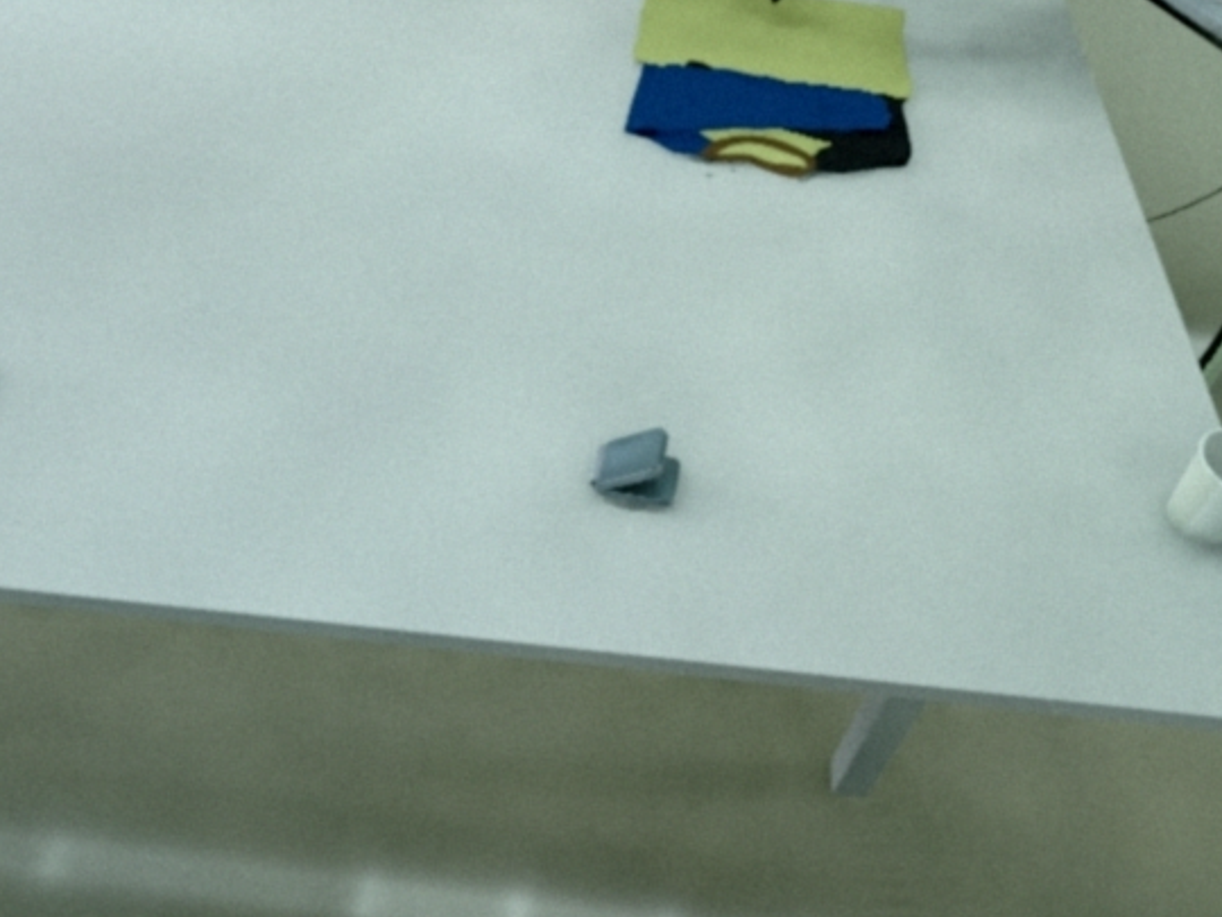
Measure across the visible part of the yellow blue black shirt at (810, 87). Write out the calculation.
Physical size ≈ 34.0 cm
Edges: (642, 64), (907, 101)
Size in the image = √((907 − 642)² + (101 − 64)²) = 268 px
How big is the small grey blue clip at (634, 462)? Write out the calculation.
Physical size ≈ 7.3 cm
Edges: (595, 456), (681, 470)
Size in the image = √((681 − 595)² + (470 − 456)²) = 87 px
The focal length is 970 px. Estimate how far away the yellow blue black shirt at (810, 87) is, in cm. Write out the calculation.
Depth = focal length × physical size ÷ size in the image = 970 × 34.0 ÷ 268 = 123.1 cm
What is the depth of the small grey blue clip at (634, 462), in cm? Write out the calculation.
Depth = focal length × physical size ÷ size in the image = 970 × 7.3 ÷ 87 = 81.4 cm
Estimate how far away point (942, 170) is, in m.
1.15
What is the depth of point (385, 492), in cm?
79.9
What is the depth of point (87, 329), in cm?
89.3
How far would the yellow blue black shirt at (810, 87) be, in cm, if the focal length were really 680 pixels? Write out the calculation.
Depth = focal length × physical size ÷ size in the image = 680 × 34.0 ÷ 268 = 86.3 cm
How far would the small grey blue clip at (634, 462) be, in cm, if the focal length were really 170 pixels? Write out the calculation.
Depth = focal length × physical size ÷ size in the image = 170 × 7.3 ÷ 87 = 14.3 cm
